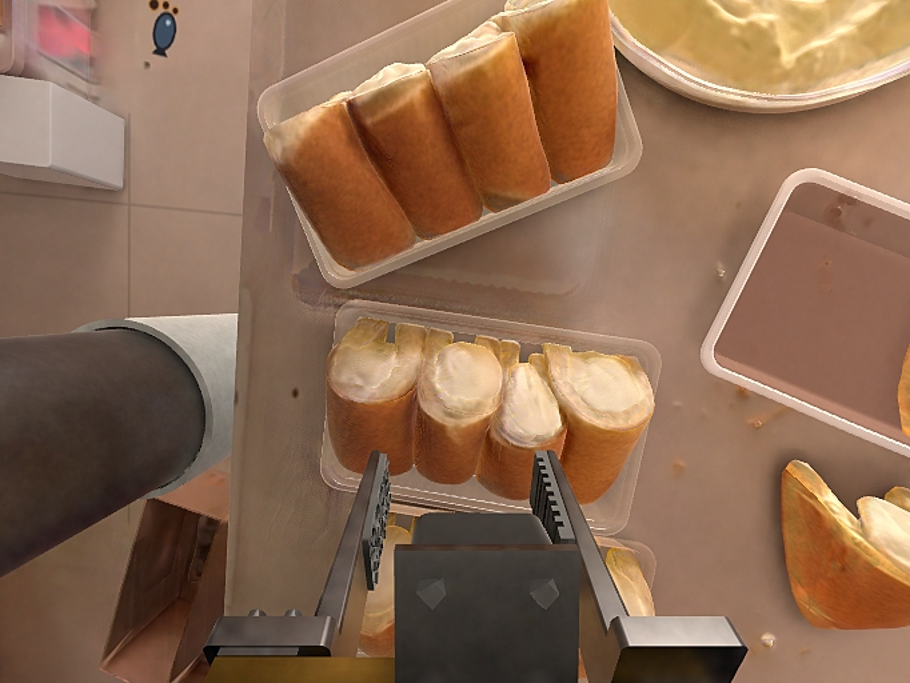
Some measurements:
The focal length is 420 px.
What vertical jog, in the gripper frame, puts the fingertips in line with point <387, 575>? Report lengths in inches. 5.6 down
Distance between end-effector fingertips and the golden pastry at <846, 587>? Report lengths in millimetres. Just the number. 272
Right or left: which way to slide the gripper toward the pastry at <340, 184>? left
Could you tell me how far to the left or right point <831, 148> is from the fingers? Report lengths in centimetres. 23.8 to the right
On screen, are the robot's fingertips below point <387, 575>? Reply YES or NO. NO
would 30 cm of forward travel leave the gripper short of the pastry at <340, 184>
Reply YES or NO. NO
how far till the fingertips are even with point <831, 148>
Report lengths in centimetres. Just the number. 17.6
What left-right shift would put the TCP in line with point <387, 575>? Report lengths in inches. 1.8 to the left
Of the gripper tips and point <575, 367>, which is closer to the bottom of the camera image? the gripper tips
